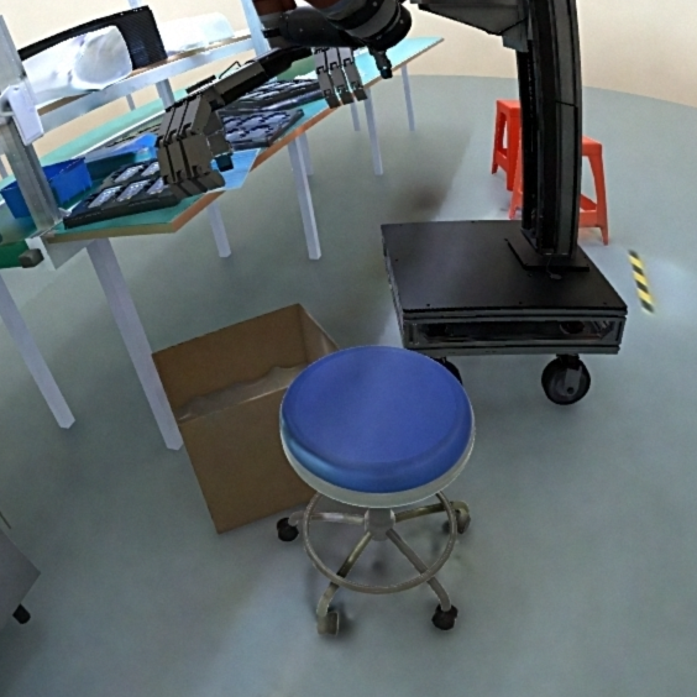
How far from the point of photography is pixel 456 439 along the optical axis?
85.8 centimetres

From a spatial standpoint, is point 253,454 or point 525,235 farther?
point 525,235

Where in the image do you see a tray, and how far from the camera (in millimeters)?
(146, 202), 952 millimeters

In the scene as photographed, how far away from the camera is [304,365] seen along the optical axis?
1.473 m

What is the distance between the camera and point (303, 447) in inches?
33.77

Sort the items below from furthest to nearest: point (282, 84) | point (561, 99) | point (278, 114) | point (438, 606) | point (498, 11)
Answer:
point (282, 84) → point (278, 114) → point (561, 99) → point (498, 11) → point (438, 606)

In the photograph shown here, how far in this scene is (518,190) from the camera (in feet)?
8.326

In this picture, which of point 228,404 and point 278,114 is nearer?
point 228,404

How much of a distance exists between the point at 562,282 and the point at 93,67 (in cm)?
116.8

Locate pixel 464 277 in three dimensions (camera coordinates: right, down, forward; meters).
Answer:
(0.293, -0.185, 1.416)

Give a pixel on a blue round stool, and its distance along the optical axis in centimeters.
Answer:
(397,409), 90.7 centimeters

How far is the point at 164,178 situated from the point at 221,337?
1.936ft

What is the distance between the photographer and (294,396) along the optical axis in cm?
94.3

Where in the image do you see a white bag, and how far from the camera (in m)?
(72, 63), 0.984 m

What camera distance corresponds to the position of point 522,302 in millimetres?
1310

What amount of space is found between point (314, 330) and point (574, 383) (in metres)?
0.721

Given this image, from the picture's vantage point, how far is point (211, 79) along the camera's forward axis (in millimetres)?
876

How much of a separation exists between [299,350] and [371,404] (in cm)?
56.9

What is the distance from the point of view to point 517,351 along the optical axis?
1.367 meters

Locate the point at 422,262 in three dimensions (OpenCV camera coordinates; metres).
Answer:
(0.198, -0.229, 1.494)
